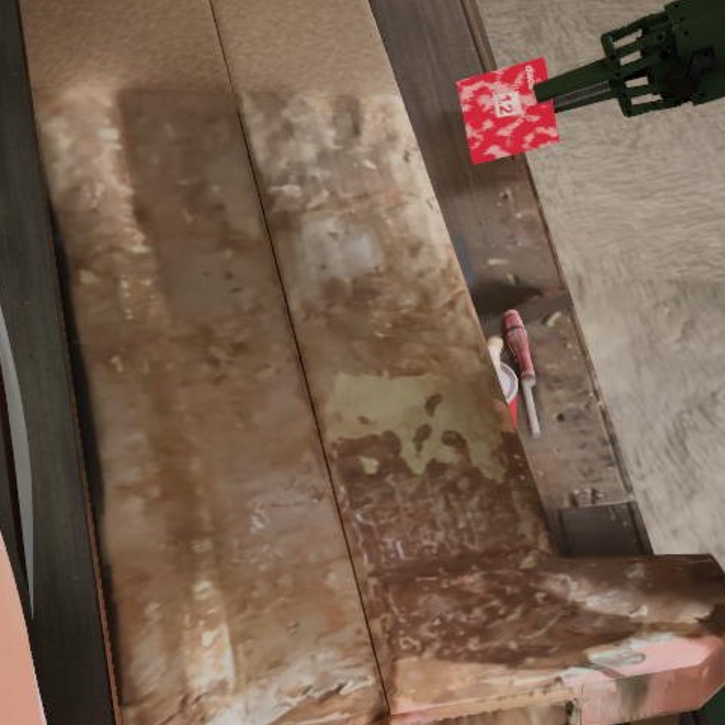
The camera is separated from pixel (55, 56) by 3.23 m.
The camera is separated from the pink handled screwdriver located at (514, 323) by 3.07 m.
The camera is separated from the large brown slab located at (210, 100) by 3.09 m.
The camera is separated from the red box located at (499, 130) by 3.17 m.
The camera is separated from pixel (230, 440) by 2.72 m.
